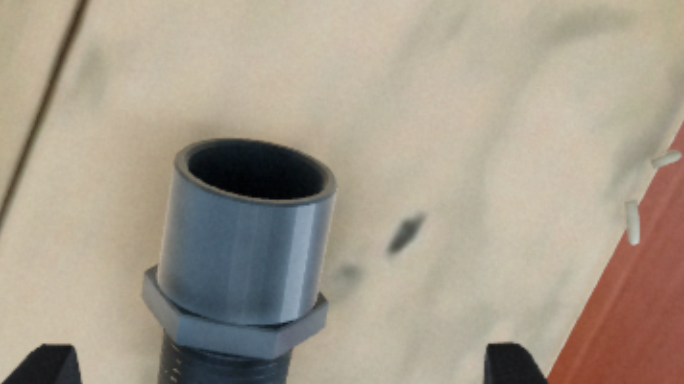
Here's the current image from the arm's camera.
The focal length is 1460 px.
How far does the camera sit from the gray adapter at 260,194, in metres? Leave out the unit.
0.239

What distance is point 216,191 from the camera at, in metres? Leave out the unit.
0.215

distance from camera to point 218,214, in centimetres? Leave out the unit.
21.6

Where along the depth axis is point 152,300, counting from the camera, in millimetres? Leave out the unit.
230

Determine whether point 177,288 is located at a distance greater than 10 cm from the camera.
yes

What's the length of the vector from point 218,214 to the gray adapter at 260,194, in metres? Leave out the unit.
0.024

